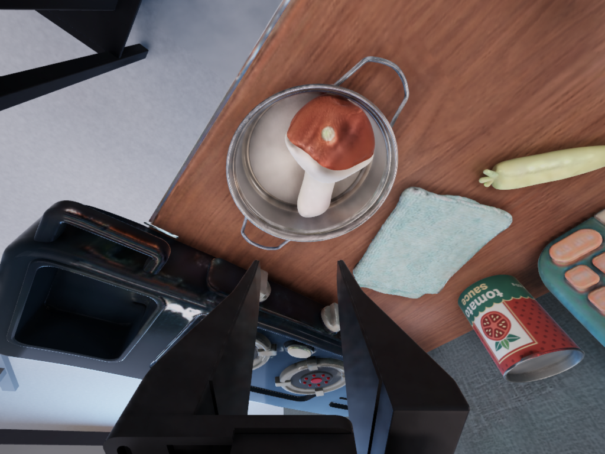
closer: the tomato sauce can at (519, 358) or the surface at (29, 33)	The tomato sauce can at (519, 358).
range the light teal cloth at (431, 229) to the tomato sauce can at (519, 358)	14.0 cm.
depth to the light teal cloth at (431, 229)	21.7 cm.
camera depth of the mushroom at (334, 148)	12.8 cm.
the surface at (157, 227) camera range	20.6 cm.
